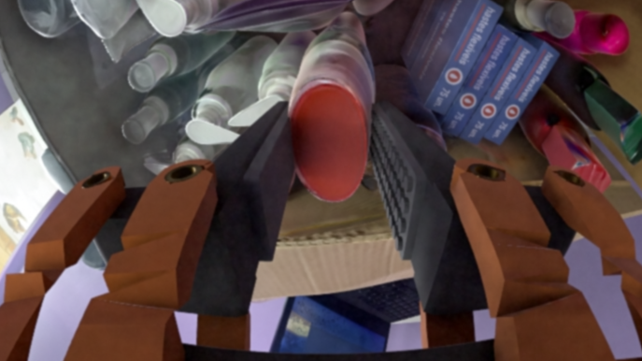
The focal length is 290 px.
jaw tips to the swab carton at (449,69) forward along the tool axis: 2.6 inches
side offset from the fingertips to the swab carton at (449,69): right: 2.7 inches
